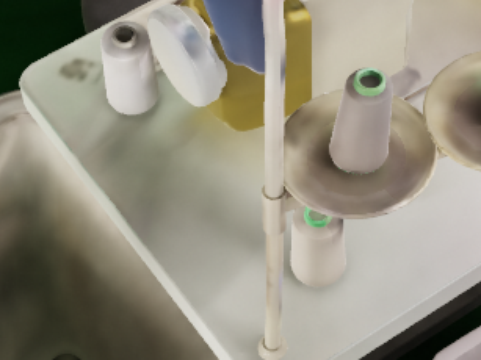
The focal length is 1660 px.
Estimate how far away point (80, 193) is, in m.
2.186
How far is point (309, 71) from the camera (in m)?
1.829
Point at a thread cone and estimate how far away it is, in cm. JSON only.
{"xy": [356, 154], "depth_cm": 148.9}
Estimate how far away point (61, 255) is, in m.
2.362
